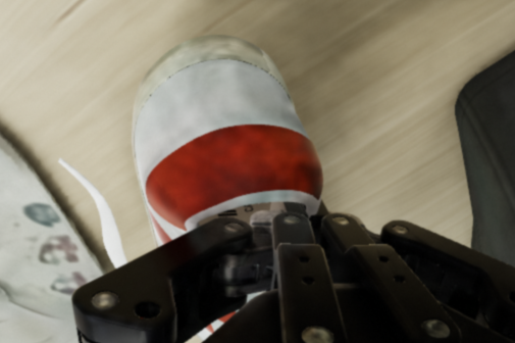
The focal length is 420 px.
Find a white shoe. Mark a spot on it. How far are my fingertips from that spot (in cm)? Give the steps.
Where the fingertips would meet: at (289, 201), depth ≈ 17.1 cm
White shoe: at (190, 158), depth ≈ 11.3 cm
Ahead = object depth − fingertip depth = 11.3 − 17.1 = -5.8 cm
Right of the fingertips ≈ -3.9 cm
Down from the fingertips ≈ -1.6 cm
Total distance = √(ahead² + right² + down²) = √((-5.8)² + (-3.9)² + (-1.6)²) = 7.2 cm
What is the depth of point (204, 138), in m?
0.11
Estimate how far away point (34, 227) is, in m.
0.25
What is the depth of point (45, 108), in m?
0.21
